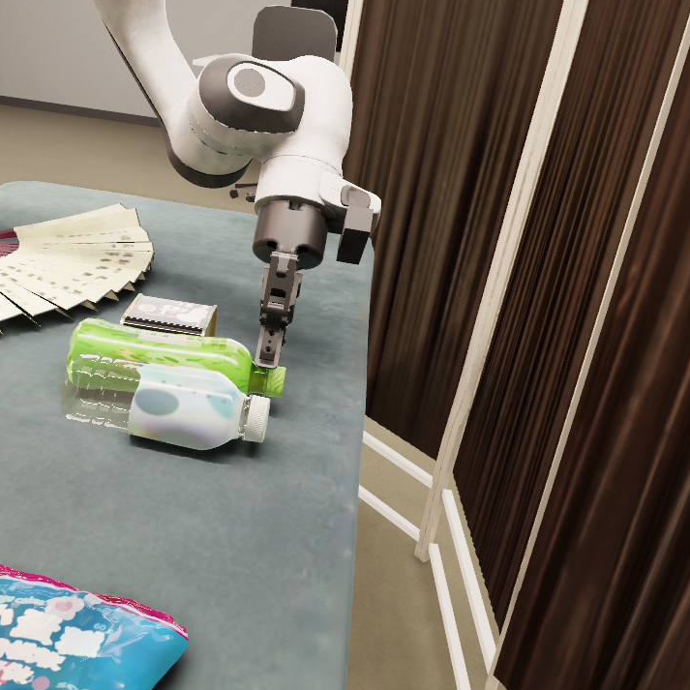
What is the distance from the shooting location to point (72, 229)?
1.07 metres

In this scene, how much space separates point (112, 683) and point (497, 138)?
4.029ft

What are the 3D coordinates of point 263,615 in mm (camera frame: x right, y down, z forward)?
(-55, 177, 500)

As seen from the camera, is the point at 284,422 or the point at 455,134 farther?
the point at 455,134

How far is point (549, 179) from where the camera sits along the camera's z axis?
4.275ft

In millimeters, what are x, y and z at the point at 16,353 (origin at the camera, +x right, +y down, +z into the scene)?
(-345, 10, 751)

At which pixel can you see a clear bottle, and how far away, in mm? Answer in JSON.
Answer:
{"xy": [136, 405], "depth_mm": 623}

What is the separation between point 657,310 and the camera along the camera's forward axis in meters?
0.87

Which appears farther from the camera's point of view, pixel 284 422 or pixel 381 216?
pixel 381 216

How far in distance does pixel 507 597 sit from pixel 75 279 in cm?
80.9

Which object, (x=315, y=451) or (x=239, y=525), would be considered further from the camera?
(x=315, y=451)

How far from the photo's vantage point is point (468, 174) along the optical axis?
1.46 metres

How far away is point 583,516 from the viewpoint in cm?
98.7

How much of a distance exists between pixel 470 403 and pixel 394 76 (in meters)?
0.69

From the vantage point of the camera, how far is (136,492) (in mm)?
587

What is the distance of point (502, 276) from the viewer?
1446 millimetres

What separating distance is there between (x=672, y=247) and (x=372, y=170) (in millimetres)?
871

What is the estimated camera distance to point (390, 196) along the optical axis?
159.6 cm
